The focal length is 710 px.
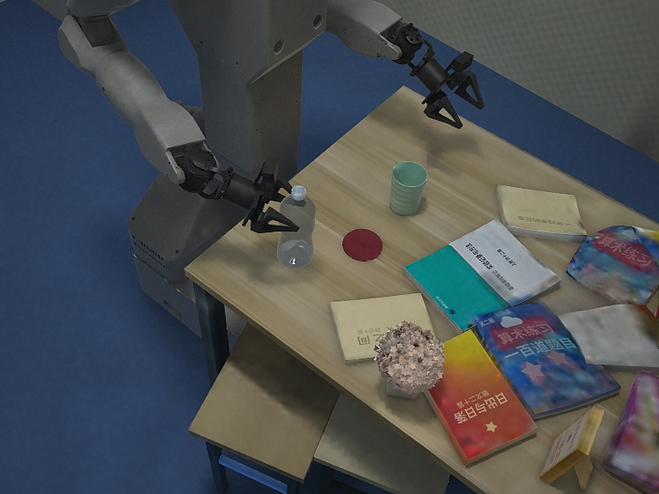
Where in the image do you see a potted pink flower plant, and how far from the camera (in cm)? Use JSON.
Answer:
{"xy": [414, 363], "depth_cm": 122.6}

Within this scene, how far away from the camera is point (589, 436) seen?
1.155 m

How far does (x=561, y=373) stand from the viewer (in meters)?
1.367

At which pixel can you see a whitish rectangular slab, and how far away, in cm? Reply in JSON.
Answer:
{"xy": [625, 345], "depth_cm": 141.4}

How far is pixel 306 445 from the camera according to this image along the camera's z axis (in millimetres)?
1581

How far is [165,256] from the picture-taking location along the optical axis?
1.979 m

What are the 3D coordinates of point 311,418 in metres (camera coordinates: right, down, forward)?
(-0.042, 0.392, 1.622)

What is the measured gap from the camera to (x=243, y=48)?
1.418 metres

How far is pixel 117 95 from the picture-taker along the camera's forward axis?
1.383m

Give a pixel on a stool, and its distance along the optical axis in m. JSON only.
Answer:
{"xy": [272, 422], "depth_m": 1.610}

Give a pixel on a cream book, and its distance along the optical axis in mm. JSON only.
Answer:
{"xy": [518, 219], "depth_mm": 1620}

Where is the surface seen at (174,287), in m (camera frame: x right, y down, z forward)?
(-0.446, 0.117, 2.043)

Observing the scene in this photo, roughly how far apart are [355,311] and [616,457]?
54.9cm

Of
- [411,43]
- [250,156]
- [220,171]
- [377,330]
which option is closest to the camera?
[220,171]

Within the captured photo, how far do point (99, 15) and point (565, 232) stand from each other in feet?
3.616

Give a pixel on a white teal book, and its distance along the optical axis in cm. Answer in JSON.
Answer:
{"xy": [513, 286], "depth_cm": 150.6}

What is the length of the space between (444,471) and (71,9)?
4.084ft

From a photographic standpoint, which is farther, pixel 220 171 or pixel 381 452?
pixel 381 452

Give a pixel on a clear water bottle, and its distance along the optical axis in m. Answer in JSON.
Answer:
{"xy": [297, 246], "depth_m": 1.411}

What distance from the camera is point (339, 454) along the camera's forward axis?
1.567m

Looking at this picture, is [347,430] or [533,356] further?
[347,430]

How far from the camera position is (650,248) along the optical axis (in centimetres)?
157.6

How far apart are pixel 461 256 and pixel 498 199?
21.8cm
